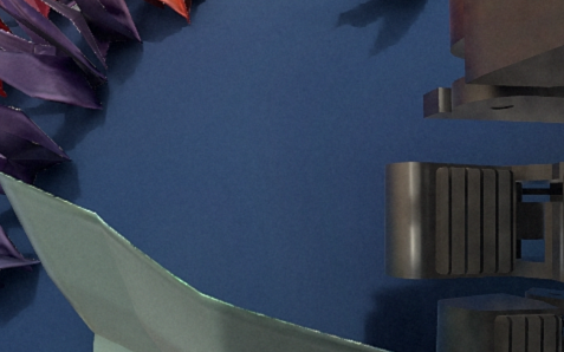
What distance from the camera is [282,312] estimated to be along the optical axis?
7.09 inches

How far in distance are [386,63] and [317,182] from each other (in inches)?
2.58

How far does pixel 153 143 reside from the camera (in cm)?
22.2

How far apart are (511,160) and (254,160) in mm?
109

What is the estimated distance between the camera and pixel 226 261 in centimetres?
19.3

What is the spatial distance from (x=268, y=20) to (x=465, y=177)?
0.562 feet

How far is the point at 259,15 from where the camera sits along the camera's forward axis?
236 mm

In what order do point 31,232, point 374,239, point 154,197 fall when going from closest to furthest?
point 31,232 → point 374,239 → point 154,197

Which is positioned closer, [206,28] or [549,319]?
[549,319]

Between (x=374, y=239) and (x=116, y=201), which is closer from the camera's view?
(x=374, y=239)

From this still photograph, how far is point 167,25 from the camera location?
247mm

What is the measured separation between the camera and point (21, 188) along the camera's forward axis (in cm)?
10.7

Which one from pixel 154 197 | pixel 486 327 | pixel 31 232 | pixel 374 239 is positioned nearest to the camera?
pixel 486 327

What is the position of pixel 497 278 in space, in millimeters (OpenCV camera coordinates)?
(82, 39, 167)

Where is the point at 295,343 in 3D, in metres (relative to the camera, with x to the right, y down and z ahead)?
(0.002, 0.028, 0.075)

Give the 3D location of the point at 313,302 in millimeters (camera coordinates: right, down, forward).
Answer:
(13, 50, 179)

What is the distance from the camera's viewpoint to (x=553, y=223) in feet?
0.303

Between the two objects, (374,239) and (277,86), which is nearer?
(374,239)

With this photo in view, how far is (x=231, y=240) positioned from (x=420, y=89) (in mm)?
107

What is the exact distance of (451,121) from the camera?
194 millimetres

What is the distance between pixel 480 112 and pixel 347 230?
129 millimetres

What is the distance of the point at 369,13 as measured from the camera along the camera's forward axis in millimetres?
223

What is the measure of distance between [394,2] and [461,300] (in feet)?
0.555
